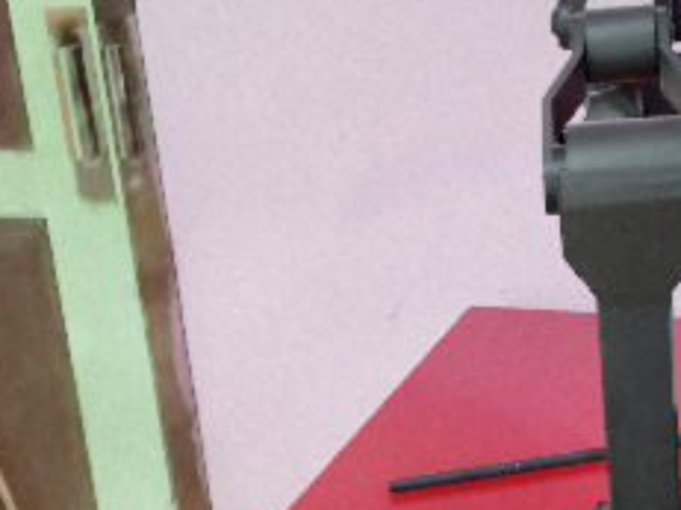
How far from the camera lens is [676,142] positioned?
85.8 cm

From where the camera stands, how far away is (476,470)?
1.39 m

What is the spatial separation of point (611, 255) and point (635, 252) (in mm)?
12

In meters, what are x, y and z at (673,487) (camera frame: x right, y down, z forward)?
(0.179, 0.125, 0.948)

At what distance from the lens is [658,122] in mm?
870

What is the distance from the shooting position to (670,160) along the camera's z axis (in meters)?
0.86

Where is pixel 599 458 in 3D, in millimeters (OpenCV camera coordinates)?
(205, 161, 1401)

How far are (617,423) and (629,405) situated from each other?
13 mm

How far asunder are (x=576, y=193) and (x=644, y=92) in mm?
292

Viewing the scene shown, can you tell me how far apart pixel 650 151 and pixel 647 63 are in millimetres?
75

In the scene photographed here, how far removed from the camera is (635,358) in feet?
3.00

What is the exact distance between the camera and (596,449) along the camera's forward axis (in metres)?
1.40

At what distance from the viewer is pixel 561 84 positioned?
90.3 cm

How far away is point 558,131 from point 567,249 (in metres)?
0.07

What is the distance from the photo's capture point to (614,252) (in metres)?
0.88

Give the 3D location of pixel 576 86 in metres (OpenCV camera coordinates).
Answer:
(0.122, -0.087, 0.922)

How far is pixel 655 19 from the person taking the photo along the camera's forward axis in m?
0.92

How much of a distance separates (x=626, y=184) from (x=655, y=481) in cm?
18.2
